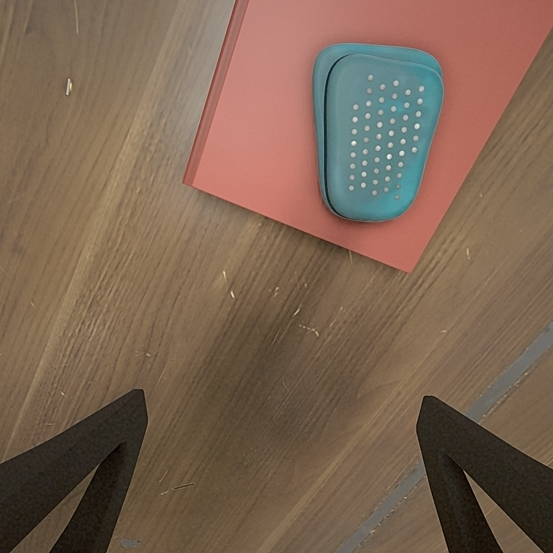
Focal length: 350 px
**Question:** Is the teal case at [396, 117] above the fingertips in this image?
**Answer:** Yes.

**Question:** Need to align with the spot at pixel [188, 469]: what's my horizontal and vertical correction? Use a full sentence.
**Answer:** The alignment correction needed for the spot at pixel [188, 469] in the gripper's own frame is 9.2 centimetres left and 23.2 centimetres down.

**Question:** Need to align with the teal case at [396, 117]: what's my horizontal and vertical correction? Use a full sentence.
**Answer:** The alignment correction needed for the teal case at [396, 117] in the gripper's own frame is 5.6 centimetres right and 8.5 centimetres up.

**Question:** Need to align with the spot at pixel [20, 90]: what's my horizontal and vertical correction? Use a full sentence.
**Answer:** The alignment correction needed for the spot at pixel [20, 90] in the gripper's own frame is 17.4 centimetres left and 10.2 centimetres up.

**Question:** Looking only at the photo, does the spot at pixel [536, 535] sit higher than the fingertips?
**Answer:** No.

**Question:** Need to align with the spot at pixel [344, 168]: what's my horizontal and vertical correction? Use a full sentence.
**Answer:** The alignment correction needed for the spot at pixel [344, 168] in the gripper's own frame is 3.2 centimetres right and 6.0 centimetres up.

